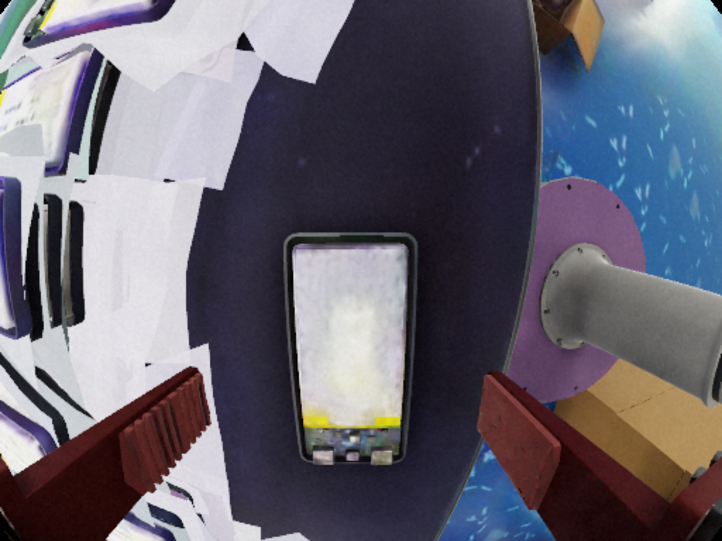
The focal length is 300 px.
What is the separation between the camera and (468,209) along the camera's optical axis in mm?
153

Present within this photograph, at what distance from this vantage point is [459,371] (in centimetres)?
16.5

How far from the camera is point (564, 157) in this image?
2.737 feet

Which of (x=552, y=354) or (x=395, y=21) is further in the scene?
(x=552, y=354)

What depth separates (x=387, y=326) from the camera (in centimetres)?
14.6

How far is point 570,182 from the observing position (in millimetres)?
552

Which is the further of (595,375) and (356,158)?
(595,375)

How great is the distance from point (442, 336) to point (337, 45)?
174 millimetres

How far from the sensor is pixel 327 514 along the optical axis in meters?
0.18

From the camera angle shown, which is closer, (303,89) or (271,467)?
(303,89)

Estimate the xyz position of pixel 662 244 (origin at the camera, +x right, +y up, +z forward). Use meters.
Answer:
(1.334, 0.116, 0.876)

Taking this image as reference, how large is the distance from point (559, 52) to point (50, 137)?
53.90 inches

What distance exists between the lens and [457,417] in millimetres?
170

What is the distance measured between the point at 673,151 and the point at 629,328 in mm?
1323

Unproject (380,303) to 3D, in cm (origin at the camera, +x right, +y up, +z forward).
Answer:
(0.9, -1.6, 14.5)

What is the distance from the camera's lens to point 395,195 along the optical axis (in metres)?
0.15

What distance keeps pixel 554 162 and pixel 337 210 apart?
3.315ft

